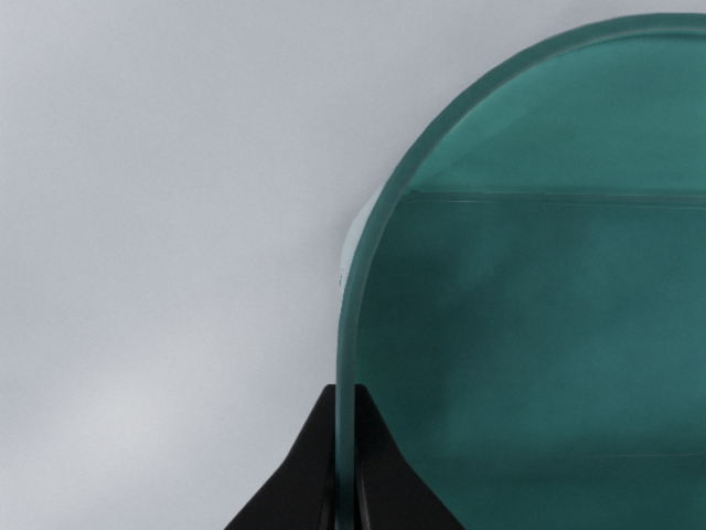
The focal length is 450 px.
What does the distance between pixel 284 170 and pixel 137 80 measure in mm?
77

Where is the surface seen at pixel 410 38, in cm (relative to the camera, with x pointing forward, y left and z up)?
(21.4, -2.8, 10.8)

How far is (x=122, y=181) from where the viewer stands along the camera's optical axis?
8.10 inches

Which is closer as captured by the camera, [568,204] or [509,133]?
[509,133]

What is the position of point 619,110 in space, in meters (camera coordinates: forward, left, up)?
(0.111, -0.066, 0.038)

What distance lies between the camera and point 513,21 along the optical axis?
21.8 cm

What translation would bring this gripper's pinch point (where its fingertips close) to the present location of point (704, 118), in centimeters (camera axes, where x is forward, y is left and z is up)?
(0.7, -9.4, 7.2)

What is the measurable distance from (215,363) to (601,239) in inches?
7.94

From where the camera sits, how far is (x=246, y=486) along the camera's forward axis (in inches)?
8.68

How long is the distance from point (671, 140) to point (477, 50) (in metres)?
0.111

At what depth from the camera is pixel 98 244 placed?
0.206 m

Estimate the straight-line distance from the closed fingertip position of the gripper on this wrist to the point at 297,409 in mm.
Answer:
119

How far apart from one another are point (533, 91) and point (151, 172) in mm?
172

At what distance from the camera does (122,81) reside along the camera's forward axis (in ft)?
0.666

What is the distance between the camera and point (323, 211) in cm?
21.5

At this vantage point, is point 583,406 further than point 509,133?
Yes

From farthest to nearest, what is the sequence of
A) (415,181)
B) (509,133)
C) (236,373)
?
(236,373) → (415,181) → (509,133)

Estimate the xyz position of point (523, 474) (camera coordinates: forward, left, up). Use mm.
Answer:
(225, -85, -105)

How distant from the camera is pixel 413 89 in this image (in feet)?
0.708

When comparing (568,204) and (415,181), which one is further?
(568,204)

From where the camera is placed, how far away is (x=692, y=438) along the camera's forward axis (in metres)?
0.239

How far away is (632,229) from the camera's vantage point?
228 mm

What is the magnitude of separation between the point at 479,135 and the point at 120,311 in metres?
0.176

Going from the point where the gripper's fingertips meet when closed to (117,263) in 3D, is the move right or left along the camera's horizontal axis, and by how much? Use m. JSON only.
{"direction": "left", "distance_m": 0.107}

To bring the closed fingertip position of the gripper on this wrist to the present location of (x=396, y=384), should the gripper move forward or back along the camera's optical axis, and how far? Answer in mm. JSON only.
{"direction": "forward", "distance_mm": 112}

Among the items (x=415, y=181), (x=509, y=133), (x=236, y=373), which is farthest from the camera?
(x=236, y=373)

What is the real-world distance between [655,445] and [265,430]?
205 mm
